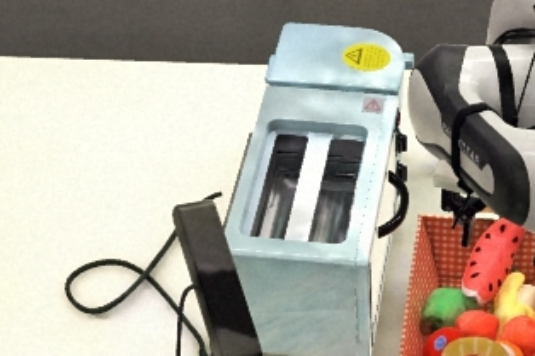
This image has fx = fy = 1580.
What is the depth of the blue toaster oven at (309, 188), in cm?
197.3
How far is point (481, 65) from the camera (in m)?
1.348
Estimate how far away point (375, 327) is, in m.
1.996
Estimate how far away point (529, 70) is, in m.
1.337
